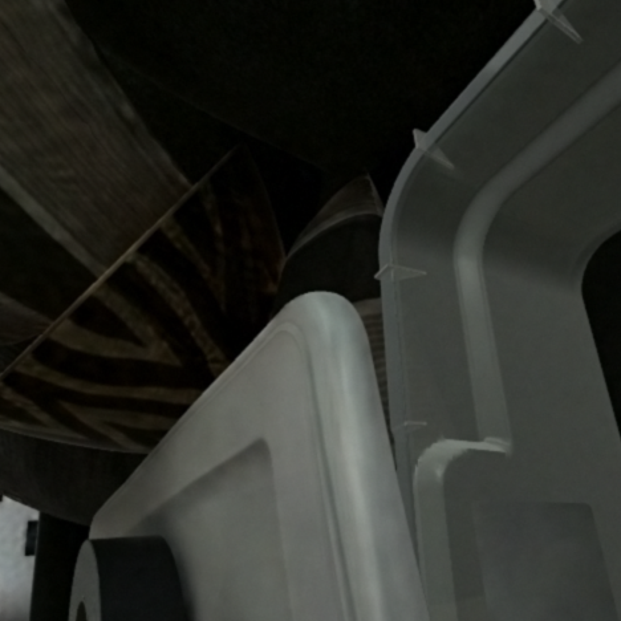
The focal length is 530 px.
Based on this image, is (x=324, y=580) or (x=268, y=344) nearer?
(x=324, y=580)

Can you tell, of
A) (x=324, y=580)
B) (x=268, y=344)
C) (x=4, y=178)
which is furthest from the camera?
(x=4, y=178)

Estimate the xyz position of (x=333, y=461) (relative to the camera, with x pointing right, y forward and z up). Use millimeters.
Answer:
(8, 172, -51)

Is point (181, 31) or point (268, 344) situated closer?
point (268, 344)

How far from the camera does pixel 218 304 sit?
0.37 meters

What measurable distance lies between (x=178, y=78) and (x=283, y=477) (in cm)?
33.0

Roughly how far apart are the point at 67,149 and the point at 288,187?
0.30m

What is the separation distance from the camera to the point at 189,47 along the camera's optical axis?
374 millimetres

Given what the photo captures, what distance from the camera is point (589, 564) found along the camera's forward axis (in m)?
0.19

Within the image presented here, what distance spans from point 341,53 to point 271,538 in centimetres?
28.2

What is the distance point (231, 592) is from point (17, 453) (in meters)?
0.57

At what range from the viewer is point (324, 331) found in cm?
19.6

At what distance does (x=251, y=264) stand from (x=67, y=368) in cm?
14.1

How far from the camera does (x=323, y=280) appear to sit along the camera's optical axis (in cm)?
33.5

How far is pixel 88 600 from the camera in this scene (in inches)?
12.90

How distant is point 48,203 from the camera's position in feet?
1.20

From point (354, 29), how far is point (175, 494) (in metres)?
0.30

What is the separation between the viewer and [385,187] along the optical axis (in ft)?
1.65

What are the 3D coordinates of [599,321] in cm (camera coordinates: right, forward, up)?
(14.8, 26.4, -0.7)

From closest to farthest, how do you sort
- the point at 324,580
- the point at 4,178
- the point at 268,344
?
the point at 324,580 → the point at 268,344 → the point at 4,178

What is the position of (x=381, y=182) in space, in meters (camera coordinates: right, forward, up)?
(0.068, 0.511, 0.115)

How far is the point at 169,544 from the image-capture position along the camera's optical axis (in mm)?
362
